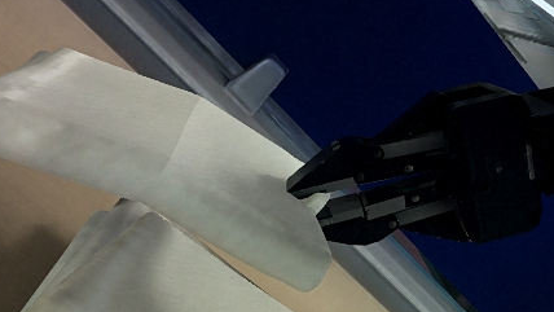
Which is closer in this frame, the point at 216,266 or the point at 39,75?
the point at 39,75

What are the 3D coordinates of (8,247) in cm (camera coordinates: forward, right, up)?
(36.7, -13.5, -4.6)

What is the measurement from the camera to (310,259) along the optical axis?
261 millimetres

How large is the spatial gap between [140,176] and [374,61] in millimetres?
623

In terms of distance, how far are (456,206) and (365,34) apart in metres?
0.528

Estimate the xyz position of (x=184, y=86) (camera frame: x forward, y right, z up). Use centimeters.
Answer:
(80.3, -10.8, 9.0)

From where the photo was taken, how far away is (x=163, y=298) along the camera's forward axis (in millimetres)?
329

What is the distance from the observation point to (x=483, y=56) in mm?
818

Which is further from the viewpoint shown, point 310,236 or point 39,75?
point 39,75

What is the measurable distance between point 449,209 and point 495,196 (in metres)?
0.030

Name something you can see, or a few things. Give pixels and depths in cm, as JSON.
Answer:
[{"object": "folded white towel", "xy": [133, 143], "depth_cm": 25.4}]

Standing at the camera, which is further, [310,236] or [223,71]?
[223,71]

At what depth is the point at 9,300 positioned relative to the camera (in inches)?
13.29

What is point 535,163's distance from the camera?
0.309 meters

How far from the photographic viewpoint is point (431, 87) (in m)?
0.832

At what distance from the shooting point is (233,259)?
1.941 ft

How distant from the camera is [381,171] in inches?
12.78

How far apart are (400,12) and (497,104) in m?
0.532
